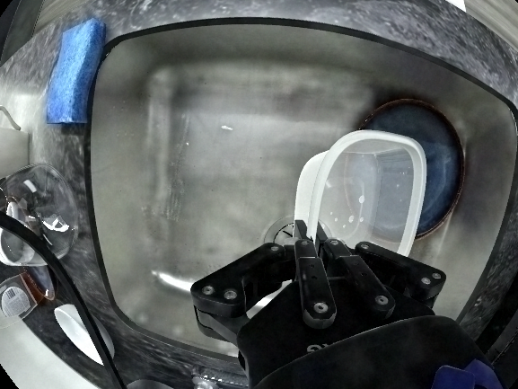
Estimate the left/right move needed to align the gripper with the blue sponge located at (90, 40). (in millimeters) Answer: About 210 mm to the left.
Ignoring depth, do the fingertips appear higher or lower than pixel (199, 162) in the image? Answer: The fingertips are lower in the image.
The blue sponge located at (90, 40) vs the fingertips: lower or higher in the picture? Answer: In the picture, the blue sponge located at (90, 40) appears higher than the fingertips.
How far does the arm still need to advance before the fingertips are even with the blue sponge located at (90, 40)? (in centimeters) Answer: The blue sponge located at (90, 40): 1.0 cm.
